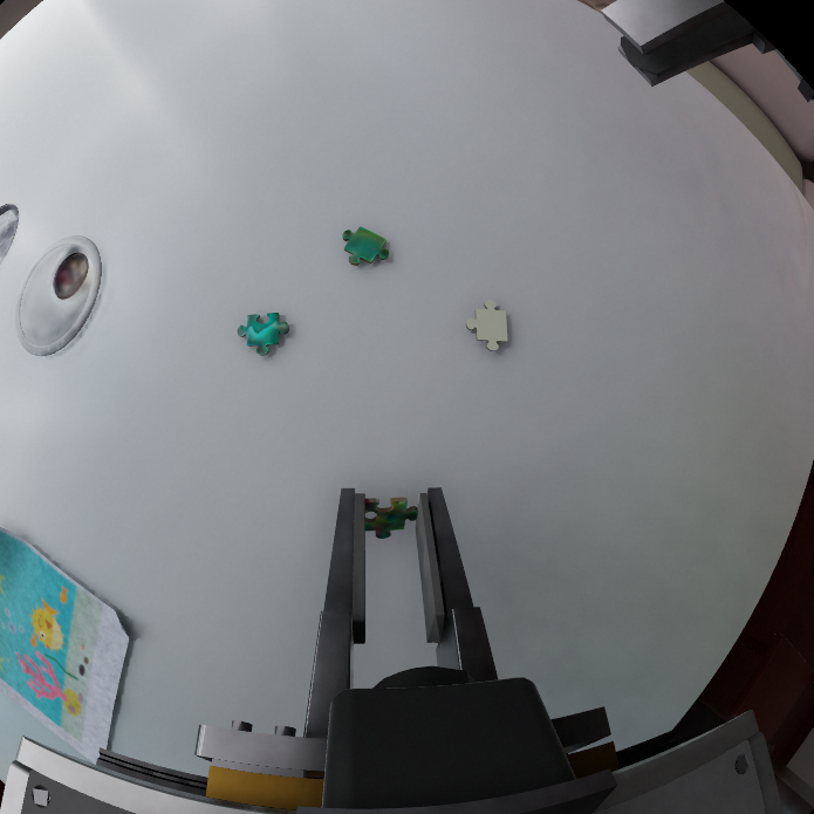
**How far is the round disc at column 60, row 288 beyond where the jaws currently end, along the gripper axis, in cm? No need to be exact. Say it as you would aloud.**
Ten centimetres.

**Sideways, where's the round disc at column 60, row 288 compared to the fingertips, in cm? No need to be exact. Say it as you would aloud.**
Left: eighteen centimetres.

